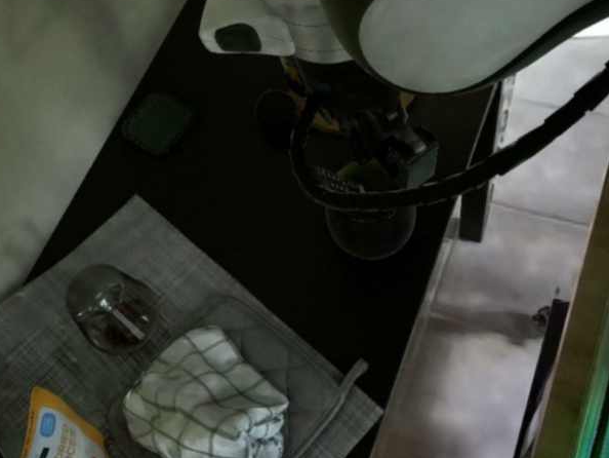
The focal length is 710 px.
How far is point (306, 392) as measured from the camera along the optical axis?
2.591 ft

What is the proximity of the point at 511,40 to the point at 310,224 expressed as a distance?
2.074 ft

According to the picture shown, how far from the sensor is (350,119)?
556mm

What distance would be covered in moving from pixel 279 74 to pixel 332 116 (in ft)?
1.525

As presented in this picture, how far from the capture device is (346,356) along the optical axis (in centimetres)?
81.6

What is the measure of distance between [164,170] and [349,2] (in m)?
0.727

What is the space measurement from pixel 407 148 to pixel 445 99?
503 mm

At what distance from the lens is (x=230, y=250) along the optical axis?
0.905m

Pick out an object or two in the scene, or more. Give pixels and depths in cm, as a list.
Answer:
- green square lid (170, 119): 101.3 cm
- white checkered cloth (209, 410): 70.4 cm

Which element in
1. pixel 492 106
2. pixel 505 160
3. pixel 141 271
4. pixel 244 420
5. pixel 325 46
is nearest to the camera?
pixel 505 160

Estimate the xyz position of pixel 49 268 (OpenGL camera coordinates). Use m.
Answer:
(-0.337, -0.052, -0.936)

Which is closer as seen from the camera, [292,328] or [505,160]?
[505,160]

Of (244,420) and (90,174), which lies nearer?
(244,420)

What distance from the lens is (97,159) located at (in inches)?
39.67

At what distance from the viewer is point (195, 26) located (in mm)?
1098

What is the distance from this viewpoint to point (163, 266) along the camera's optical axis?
35.72 inches

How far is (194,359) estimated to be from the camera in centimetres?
78.2

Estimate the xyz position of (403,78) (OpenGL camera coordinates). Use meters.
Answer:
(0.042, 0.064, -0.303)
